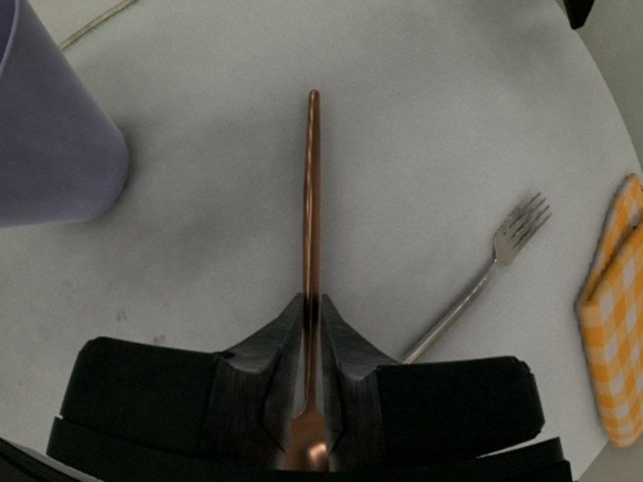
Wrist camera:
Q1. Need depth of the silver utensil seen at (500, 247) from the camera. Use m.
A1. 0.204

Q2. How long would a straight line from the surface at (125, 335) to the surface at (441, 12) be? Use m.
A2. 0.324

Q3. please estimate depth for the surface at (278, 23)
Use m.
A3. 0.176

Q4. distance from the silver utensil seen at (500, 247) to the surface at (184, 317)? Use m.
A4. 0.212

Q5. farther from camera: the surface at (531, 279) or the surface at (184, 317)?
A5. surface at (531, 279)

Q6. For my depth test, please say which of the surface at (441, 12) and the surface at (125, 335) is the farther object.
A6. surface at (441, 12)

